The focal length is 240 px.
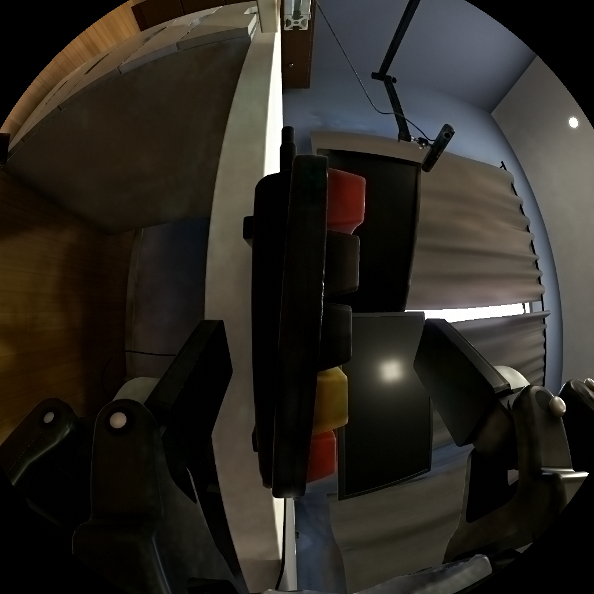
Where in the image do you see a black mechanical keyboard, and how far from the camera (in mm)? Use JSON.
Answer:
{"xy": [301, 412], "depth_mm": 54}

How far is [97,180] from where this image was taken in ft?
1.343

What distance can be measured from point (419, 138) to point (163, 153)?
662 millimetres

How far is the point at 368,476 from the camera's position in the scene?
52.5 centimetres

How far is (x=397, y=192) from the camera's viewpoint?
2.123 feet

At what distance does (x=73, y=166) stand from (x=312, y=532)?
52.42 inches

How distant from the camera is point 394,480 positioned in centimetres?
53.0

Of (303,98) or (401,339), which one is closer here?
(401,339)

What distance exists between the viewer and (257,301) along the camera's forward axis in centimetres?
6.4

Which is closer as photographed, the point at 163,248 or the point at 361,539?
the point at 361,539

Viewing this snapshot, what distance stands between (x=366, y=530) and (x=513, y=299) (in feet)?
4.138

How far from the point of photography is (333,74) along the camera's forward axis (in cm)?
116.2

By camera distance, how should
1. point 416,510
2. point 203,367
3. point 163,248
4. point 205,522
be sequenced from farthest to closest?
point 163,248
point 416,510
point 203,367
point 205,522

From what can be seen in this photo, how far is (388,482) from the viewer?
526 millimetres

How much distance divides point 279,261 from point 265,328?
1.8 centimetres

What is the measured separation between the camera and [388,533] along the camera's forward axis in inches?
17.52

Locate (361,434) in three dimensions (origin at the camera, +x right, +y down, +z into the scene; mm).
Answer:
(181, 384, 564)

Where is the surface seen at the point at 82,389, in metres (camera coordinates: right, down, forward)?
(-0.759, 0.328, 0.539)
